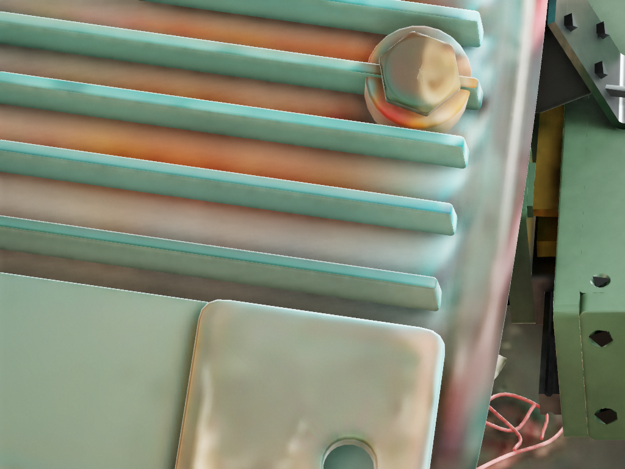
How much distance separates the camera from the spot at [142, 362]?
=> Around 45.1 cm.
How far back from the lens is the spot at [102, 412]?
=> Around 44.9 cm.
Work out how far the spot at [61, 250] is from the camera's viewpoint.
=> Around 47.0 cm.
